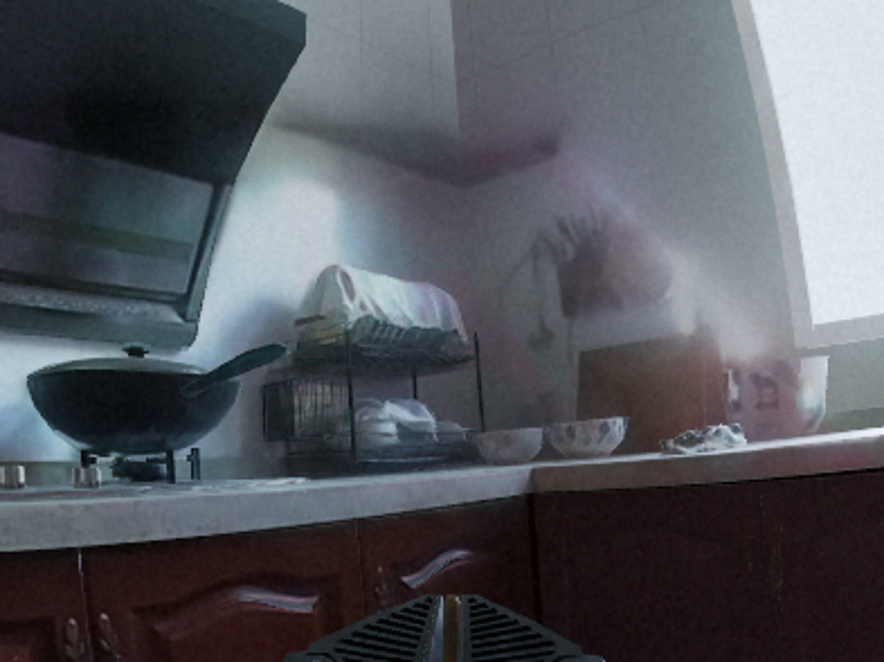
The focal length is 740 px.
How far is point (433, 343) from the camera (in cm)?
175.8
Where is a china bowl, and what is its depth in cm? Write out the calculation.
Pixel: (592, 444)
Opposite edges: (551, 443), (622, 435)
Size in pixels = sqrt((622 - 551)^2 + (443 - 435)^2) = 71 px
Physical size ≈ 15.5 cm
Depth = focal length * physical size / size in pixels = 740 * 15.5 / 71 = 161.5 cm
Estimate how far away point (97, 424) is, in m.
0.96
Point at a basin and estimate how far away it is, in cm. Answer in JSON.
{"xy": [792, 392], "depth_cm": 141.8}
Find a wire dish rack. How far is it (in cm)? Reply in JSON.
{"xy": [352, 320], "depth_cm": 154.9}
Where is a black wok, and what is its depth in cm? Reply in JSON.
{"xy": [97, 419], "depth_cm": 95.8}
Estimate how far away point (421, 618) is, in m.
0.16
